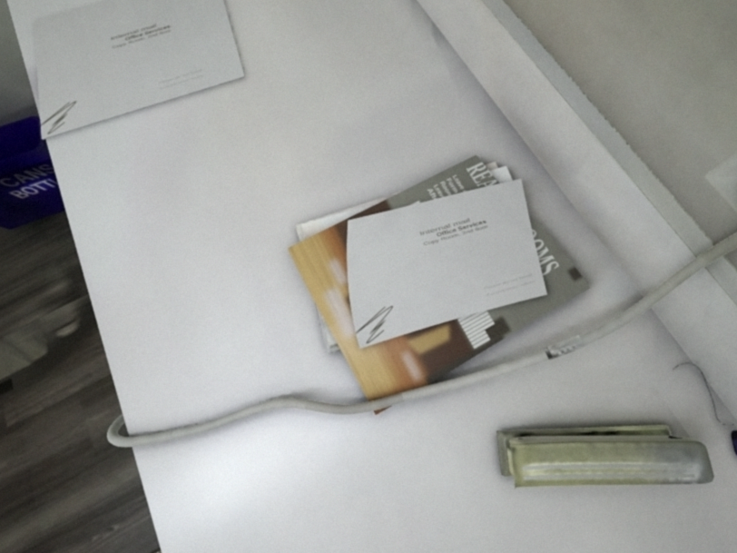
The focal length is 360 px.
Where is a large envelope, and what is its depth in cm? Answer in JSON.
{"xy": [113, 70], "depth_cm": 54.6}
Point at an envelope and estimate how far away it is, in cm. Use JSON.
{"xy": [403, 255], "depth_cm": 41.4}
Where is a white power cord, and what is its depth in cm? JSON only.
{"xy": [570, 343], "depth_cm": 33.4}
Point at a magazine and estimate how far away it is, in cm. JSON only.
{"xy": [415, 364], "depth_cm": 38.7}
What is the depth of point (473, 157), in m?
0.45
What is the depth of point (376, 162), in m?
0.48
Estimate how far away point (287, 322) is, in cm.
42.7
